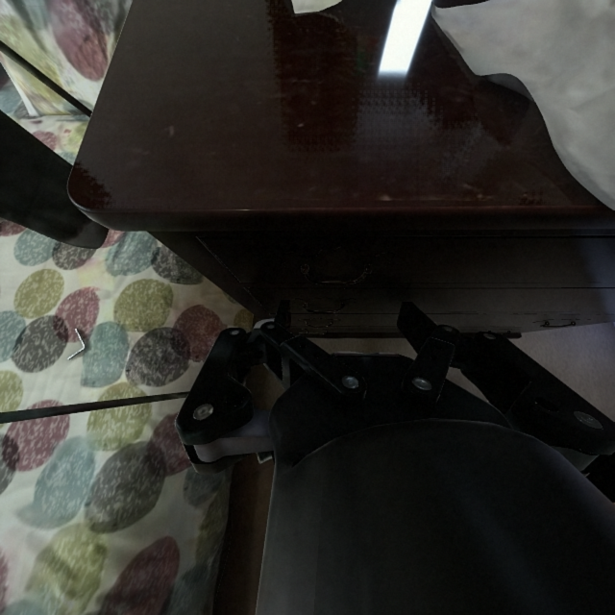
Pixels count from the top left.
**Relative to the gripper, how far over to the left or right is the dark wooden furniture at (x=315, y=265), in centimetres?**
Left by 2.2 cm.

**hand lined up w/ point (x=312, y=289) to within 1.9 cm?**
No.

**Relative to the gripper, is point (x=472, y=67) on the left?**
No.

